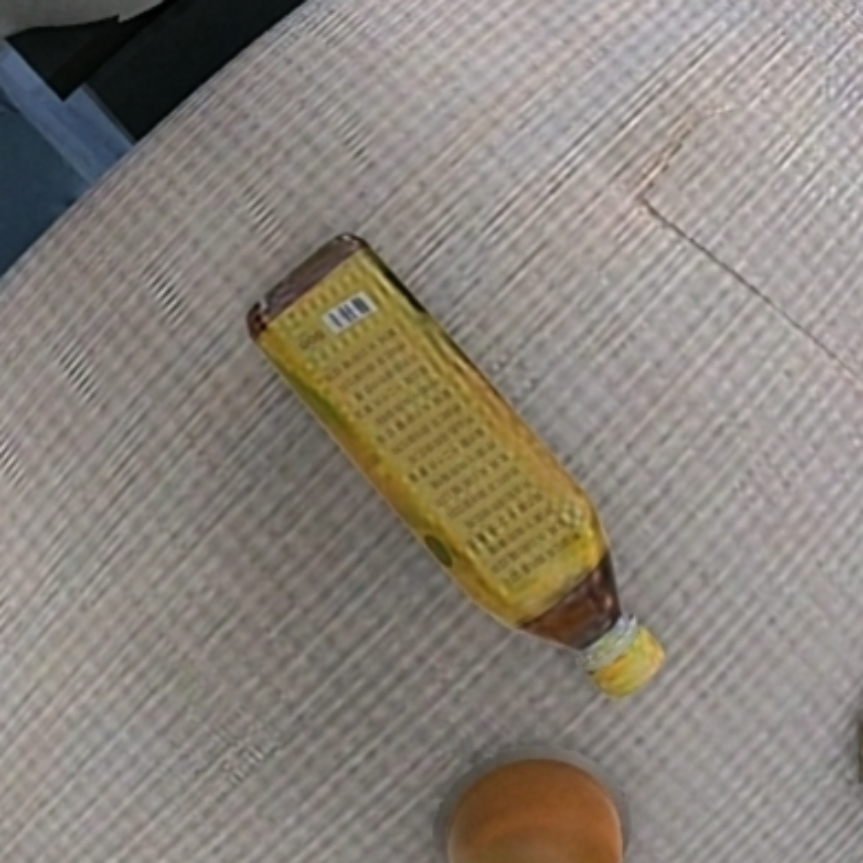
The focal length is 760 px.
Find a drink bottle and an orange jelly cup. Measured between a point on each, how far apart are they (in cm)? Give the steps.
Drink bottle: at (358, 356), depth ~ 27.0 cm
Orange jelly cup: at (557, 855), depth ~ 26.6 cm
Offset in the image plane ~ 20.7 cm
Depth offset = 27.0 - 26.6 = 0.4 cm
Total distance = sqrt(offset in the image plane**2 + depth offset**2) = sqrt(20.7**2 + 0.4**2) = 20.7 cm
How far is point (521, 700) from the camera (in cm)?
31.9
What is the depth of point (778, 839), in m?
0.31
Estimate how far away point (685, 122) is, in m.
0.34
